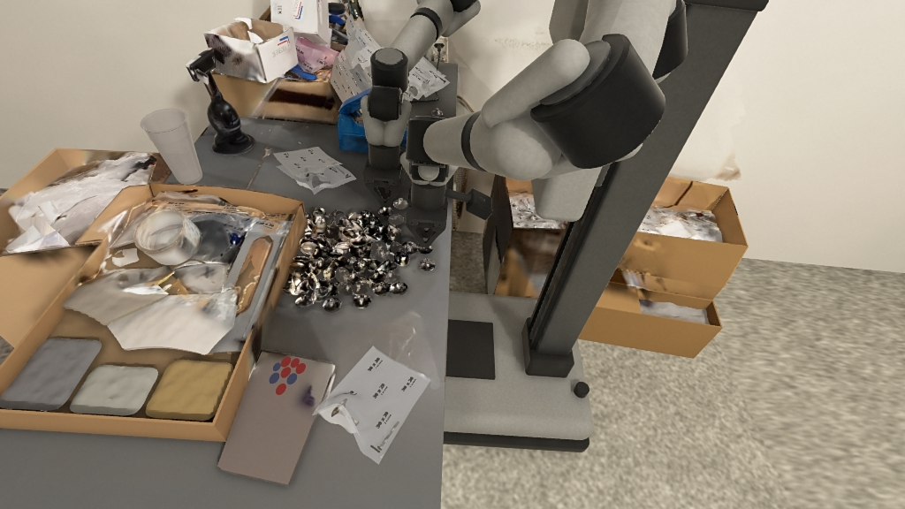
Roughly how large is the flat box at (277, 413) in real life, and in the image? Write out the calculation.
True size ≈ 16.7 cm
Edges: (253, 478), (298, 357)
Apparent size = √((298 - 253)² + (478 - 357)²) = 129 px
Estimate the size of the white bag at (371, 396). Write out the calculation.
True size ≈ 12.1 cm
Edges: (349, 432), (394, 360)
Apparent size = √((394 - 349)² + (432 - 360)²) = 85 px
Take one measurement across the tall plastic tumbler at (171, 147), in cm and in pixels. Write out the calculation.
True size ≈ 6.6 cm
Edges: (161, 155), (191, 135)
Apparent size = √((191 - 161)² + (155 - 135)²) = 36 px
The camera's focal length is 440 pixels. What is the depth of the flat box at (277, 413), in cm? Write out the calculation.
Distance = focal length × true size / apparent size = 440 × 16.7 / 129 = 57.0 cm
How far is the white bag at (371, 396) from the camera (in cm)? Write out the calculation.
Distance = focal length × true size / apparent size = 440 × 12.1 / 85 = 62.6 cm
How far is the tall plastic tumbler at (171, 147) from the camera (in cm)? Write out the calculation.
Distance = focal length × true size / apparent size = 440 × 6.6 / 36 = 80.7 cm
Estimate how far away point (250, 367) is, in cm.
63.8
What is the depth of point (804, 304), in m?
1.89
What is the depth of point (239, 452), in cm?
56.4
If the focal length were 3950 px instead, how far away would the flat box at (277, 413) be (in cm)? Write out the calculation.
Distance = focal length × true size / apparent size = 3950 × 16.7 / 129 = 511.4 cm
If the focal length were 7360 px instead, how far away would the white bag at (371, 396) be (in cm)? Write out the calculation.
Distance = focal length × true size / apparent size = 7360 × 12.1 / 85 = 1047.7 cm
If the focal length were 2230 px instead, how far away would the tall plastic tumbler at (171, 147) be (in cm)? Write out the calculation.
Distance = focal length × true size / apparent size = 2230 × 6.6 / 36 = 408.8 cm
